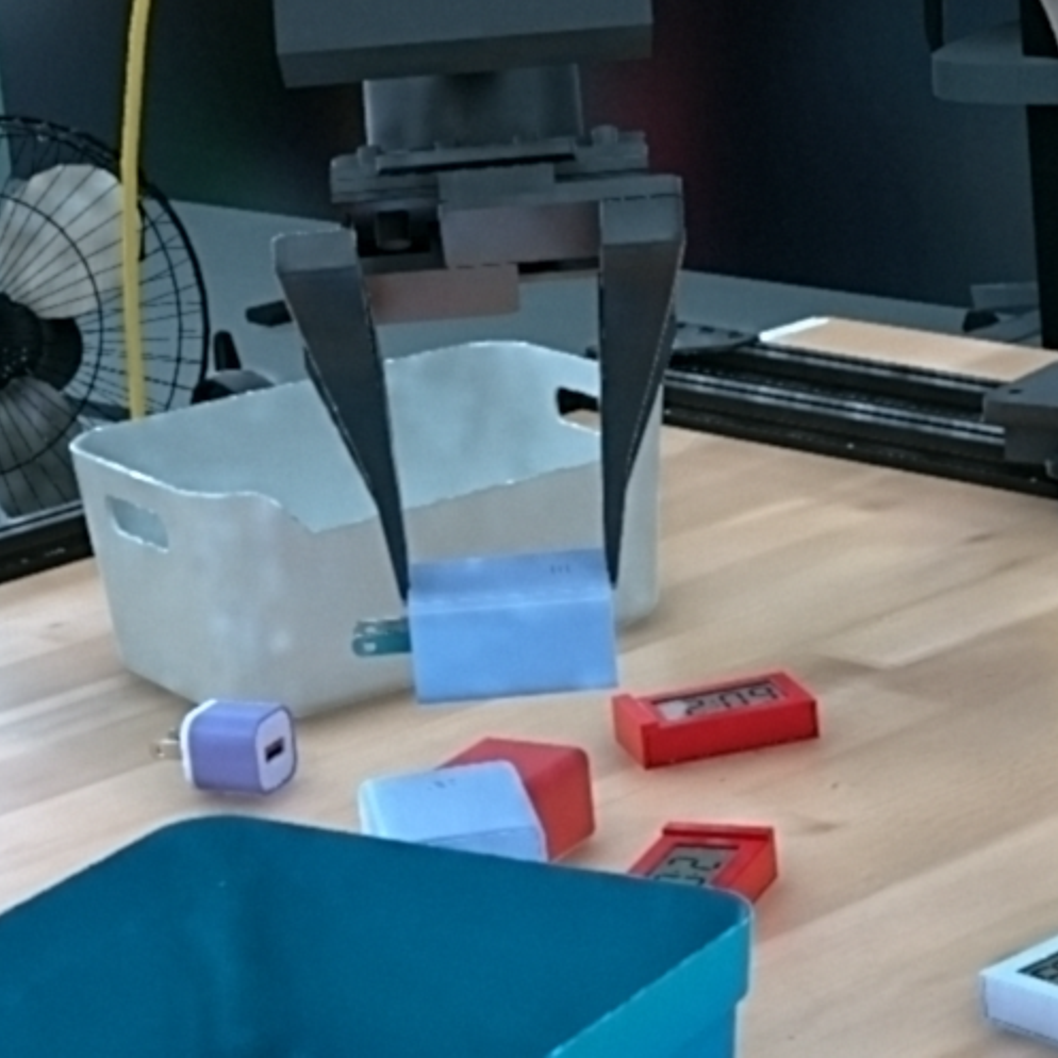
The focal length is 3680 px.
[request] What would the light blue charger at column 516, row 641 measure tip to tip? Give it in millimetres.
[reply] 71
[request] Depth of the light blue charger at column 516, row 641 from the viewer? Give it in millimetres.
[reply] 972
